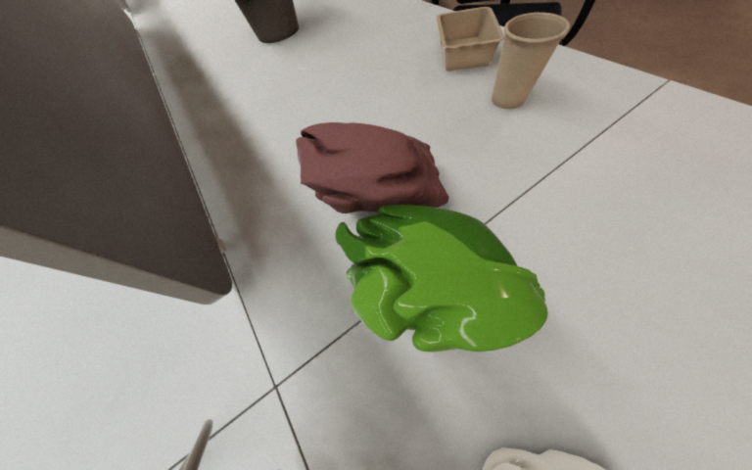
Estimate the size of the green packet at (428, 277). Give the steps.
Physical span ≈ 13.2 cm
Endpoints: (348, 279), (536, 276)
Span in pixels = √((536 − 348)² + (279 − 276)²) = 188 px
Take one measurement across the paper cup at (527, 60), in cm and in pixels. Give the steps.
Physical span ≈ 6.7 cm
Endpoints: (502, 45), (543, 69)
Span in pixels = √((543 − 502)² + (69 − 45)²) = 48 px
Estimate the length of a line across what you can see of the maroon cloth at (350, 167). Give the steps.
Physical span ≈ 14.1 cm
Endpoints: (300, 169), (434, 164)
Span in pixels = √((434 − 300)² + (169 − 164)²) = 134 px
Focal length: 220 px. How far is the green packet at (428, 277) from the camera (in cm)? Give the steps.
Depth = focal length × physical span ÷ span in pixels = 220 × 13.2 ÷ 188 = 15.4 cm
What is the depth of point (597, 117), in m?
0.336
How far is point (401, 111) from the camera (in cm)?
40.4
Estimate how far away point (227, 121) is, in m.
0.463
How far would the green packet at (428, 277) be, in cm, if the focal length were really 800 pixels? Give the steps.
Depth = focal length × physical span ÷ span in pixels = 800 × 13.2 ÷ 188 = 56.2 cm
